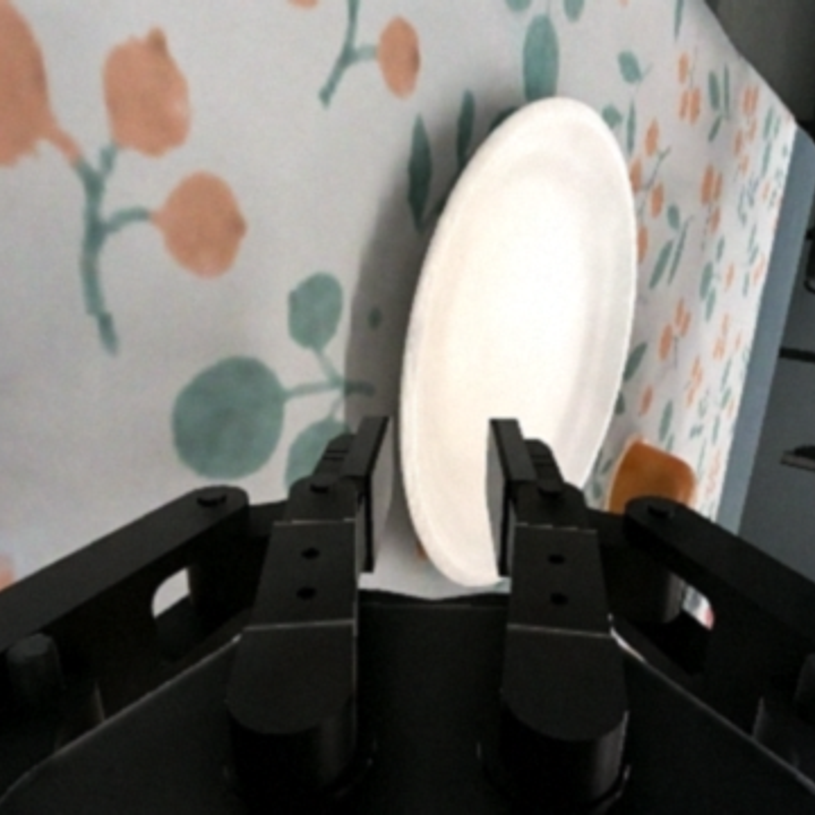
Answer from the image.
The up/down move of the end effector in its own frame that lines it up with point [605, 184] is 62 mm up.
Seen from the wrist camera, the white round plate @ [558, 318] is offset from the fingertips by 55 mm to the right.
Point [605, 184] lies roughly 203 mm from the fingertips.
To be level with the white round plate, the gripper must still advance 168 mm.
